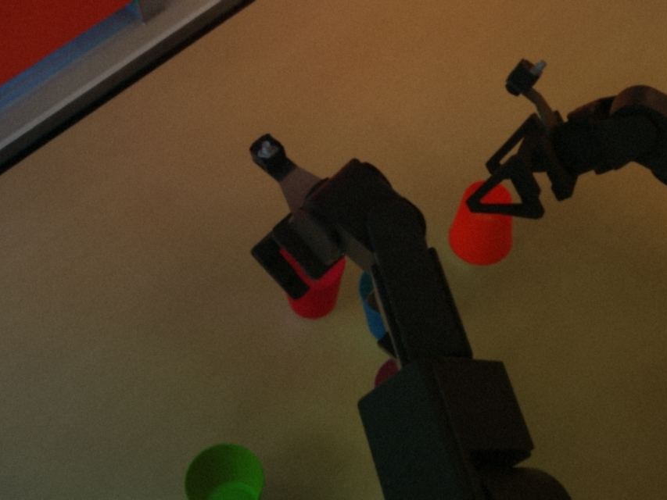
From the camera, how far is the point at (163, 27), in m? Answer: 1.38m
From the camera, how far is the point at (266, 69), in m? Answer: 1.38m
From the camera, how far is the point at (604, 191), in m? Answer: 1.26m
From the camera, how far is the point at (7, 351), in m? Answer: 1.16m
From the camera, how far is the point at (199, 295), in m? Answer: 1.19m
